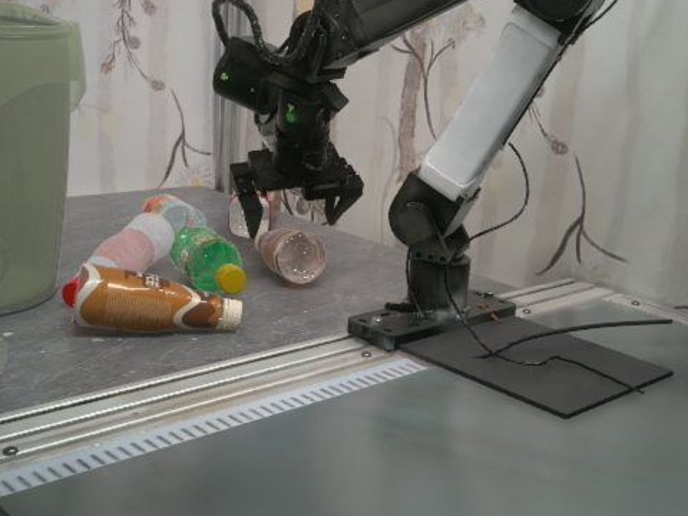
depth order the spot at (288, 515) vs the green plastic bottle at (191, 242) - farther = green plastic bottle at (191, 242)
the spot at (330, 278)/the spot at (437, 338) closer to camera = spot at (437, 338)
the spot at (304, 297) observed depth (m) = 1.13
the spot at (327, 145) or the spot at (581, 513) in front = spot at (581, 513)
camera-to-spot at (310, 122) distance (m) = 1.03
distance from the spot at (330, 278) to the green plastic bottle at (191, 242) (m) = 0.19
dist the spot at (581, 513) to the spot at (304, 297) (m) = 0.52
